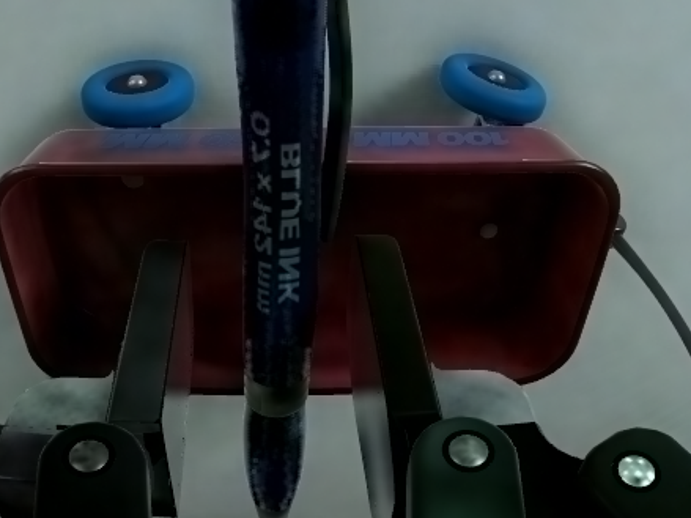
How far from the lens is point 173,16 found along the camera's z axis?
5.05 inches

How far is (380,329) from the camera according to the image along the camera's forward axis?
0.09 metres

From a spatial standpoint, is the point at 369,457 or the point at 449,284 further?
the point at 449,284

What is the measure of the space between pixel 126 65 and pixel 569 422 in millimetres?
169

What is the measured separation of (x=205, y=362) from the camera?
5.28 inches

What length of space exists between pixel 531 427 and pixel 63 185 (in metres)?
0.09

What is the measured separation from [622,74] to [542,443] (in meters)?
0.10

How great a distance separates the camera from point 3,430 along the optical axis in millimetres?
78

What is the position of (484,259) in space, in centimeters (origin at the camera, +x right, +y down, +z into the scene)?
(2.6, 0.0, 13.7)

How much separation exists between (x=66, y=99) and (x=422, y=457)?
0.339 ft

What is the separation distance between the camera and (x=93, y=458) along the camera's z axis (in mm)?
71

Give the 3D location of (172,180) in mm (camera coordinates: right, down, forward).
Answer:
(-29, -13, 121)

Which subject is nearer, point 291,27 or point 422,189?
point 291,27

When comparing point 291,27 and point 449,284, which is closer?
point 291,27

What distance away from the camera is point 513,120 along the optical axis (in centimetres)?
12.6

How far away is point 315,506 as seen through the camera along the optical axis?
233 millimetres

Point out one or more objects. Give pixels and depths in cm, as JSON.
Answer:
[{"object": "blue pen", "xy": [290, 37], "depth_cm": 7.7}]

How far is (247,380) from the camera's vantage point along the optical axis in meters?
0.12
